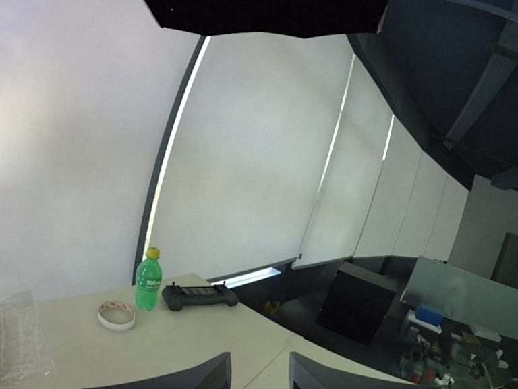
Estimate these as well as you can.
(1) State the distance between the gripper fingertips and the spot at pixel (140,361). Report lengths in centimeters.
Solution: 40.8
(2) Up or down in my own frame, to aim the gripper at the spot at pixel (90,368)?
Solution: down
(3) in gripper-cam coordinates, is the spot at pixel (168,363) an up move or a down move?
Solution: down
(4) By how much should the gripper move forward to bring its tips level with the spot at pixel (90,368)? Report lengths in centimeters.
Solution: 19.9
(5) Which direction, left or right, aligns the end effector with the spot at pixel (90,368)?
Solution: left
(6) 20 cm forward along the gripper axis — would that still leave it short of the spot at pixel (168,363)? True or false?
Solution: True.
